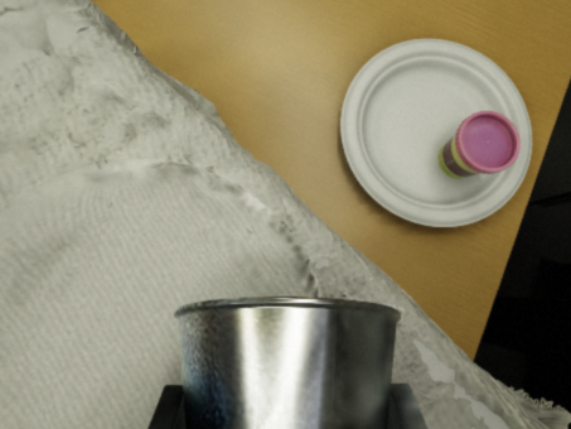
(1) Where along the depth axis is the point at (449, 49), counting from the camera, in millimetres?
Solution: The camera is 401 millimetres from the point at (449, 49).
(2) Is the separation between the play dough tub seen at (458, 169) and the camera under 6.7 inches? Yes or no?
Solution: no
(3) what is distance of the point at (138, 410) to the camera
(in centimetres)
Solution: The depth is 21.0 centimetres.
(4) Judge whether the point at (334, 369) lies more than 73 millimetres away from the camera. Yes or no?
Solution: yes
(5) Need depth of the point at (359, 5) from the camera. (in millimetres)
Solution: I'd estimate 421 millimetres.
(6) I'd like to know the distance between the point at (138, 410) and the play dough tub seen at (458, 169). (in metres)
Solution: About 0.303 metres, straight-line.
